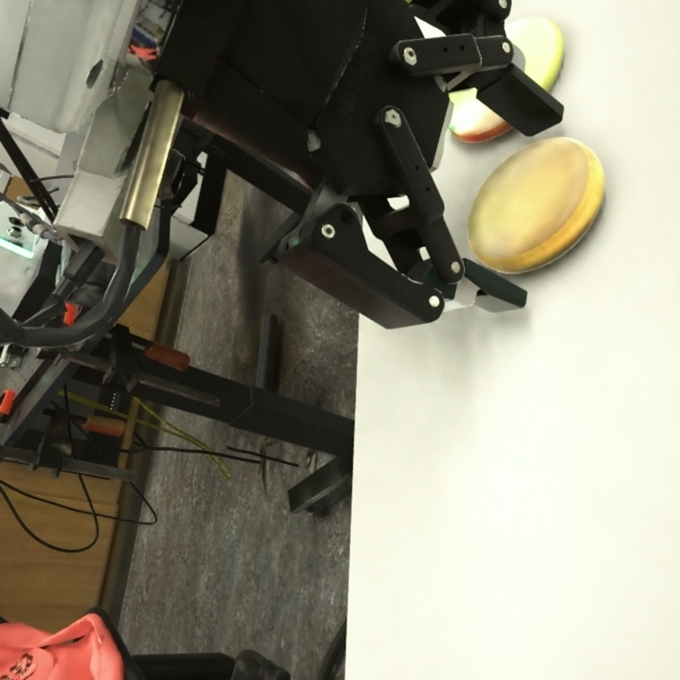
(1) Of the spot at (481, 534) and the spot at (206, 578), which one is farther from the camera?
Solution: spot at (206, 578)
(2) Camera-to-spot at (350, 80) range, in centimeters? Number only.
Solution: 18.4
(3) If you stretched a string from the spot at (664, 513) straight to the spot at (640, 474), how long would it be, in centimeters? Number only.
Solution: 1.4
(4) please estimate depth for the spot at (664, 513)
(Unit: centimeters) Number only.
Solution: 17.2
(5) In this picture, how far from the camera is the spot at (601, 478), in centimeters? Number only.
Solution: 18.9
